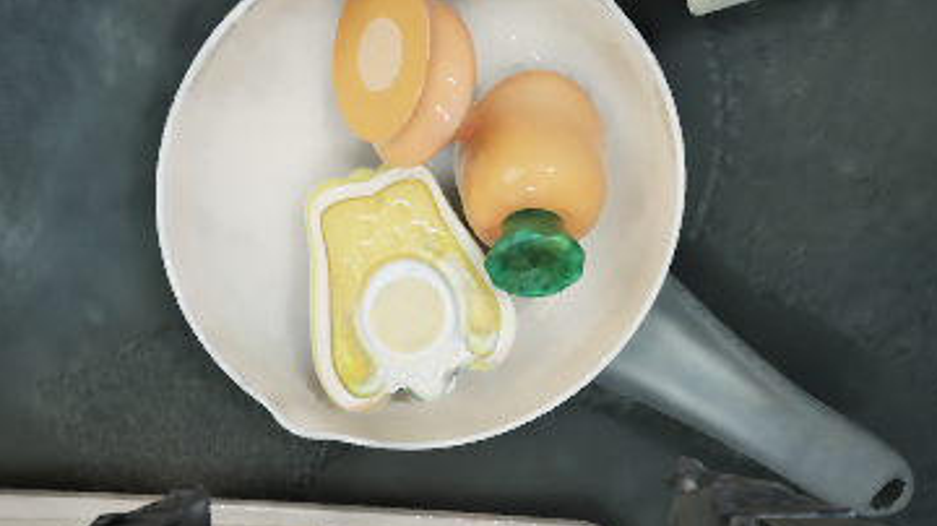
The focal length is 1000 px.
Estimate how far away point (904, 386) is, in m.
0.289
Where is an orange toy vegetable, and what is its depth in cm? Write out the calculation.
Position in the image: (540, 139)
Endpoints: (530, 70), (530, 296)
Size in pixels = 296 - 70 = 226 px
True size ≈ 5.2 cm
Distance from the camera = focal length × true size / size in pixels = 1000 × 5.2 / 226 = 23.0 cm
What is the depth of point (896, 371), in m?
0.286
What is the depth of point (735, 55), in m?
0.240
